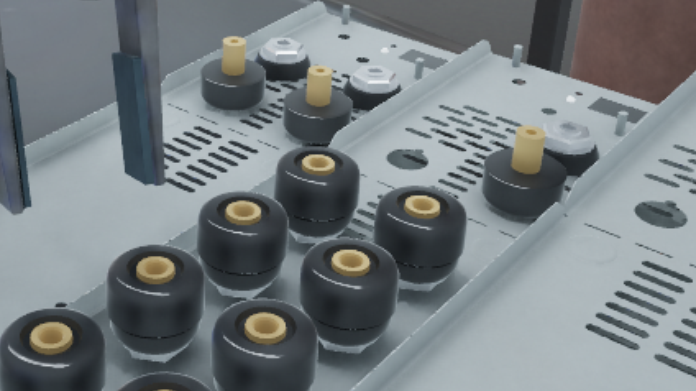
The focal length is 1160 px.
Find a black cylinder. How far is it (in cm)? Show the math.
Pixel: (243, 243)
Edges: (242, 190), (242, 290)
Size in the image = 290 - 190 = 100 px
Real size ~ 3.5 cm
Distance from the camera = focal length * real size / size in the image = 1160 * 3.5 / 100 = 40.6 cm
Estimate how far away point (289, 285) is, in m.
0.415
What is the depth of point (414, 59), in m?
0.621
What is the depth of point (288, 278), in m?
0.418
